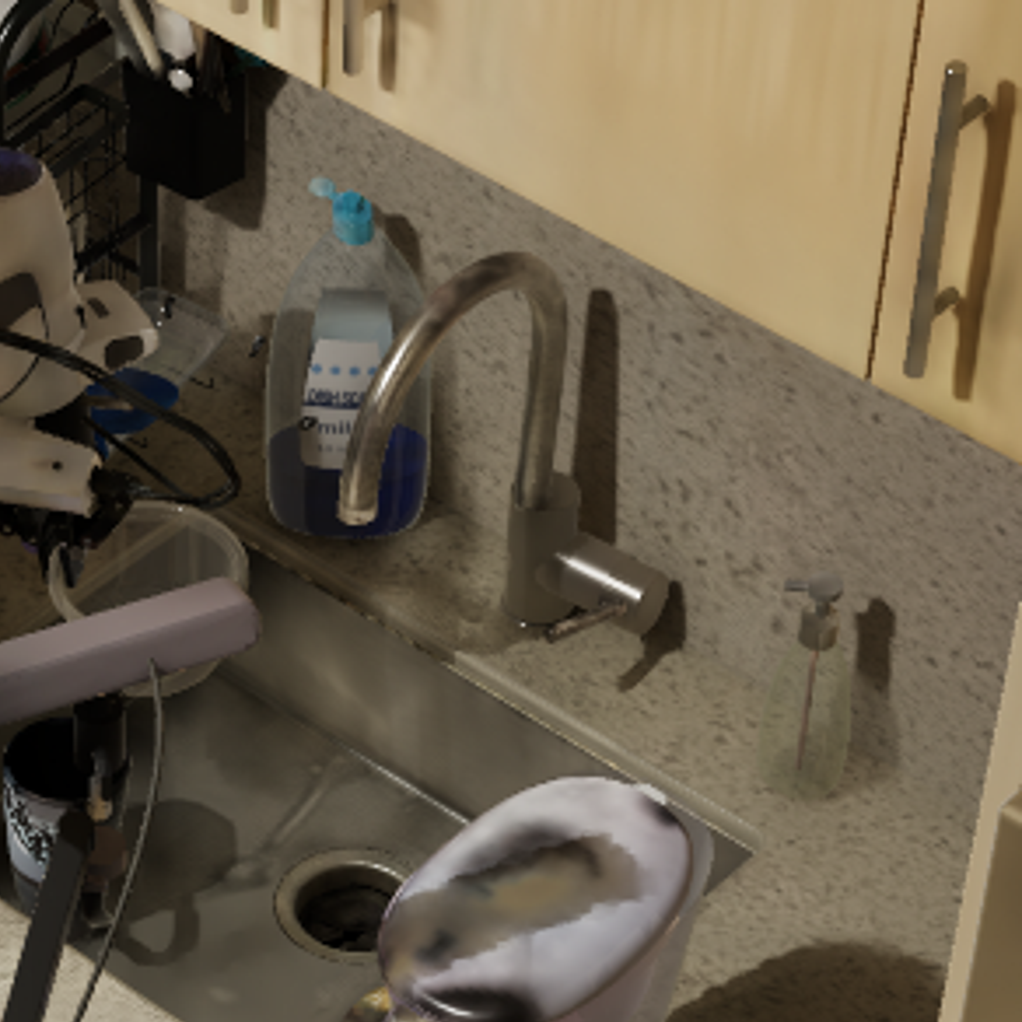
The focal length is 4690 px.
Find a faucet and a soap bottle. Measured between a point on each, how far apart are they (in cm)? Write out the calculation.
Faucet: at (544, 442), depth: about 323.0 cm
Soap bottle: at (813, 729), depth: about 317.1 cm
Gap in the image plane: about 26.7 cm
Depth gap = 323.0 - 317.1 = 5.9 cm
Distance = sqrt(gap in the image plane^2 + depth gap^2) = sqrt(26.7^2 + 5.9^2) = 27.3 cm
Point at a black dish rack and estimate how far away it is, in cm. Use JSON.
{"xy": [173, 145], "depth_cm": 331.1}
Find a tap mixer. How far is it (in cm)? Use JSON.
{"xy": [624, 600], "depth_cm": 327.3}
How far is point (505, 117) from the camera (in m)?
2.72
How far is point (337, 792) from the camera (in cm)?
345.2
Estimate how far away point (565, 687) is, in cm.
330.5
